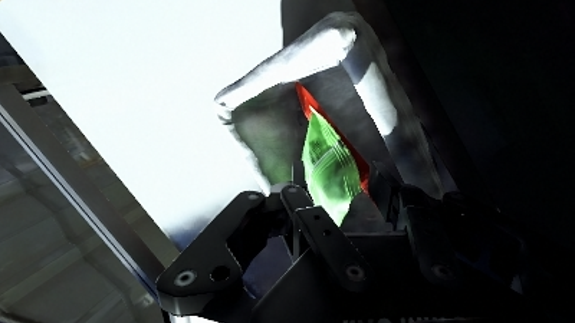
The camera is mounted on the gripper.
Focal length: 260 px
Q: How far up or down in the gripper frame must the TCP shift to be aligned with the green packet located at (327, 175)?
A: 1.1 cm down
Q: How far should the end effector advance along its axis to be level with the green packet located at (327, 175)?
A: Around 2.1 cm
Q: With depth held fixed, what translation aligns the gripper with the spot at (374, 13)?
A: 5.5 cm to the right and 11.3 cm up
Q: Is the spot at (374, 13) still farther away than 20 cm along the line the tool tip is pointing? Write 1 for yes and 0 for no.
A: 0
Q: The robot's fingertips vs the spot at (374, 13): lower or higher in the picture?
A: Lower
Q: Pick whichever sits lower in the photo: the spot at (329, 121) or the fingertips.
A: The fingertips
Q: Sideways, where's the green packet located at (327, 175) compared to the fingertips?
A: 0.2 cm to the left
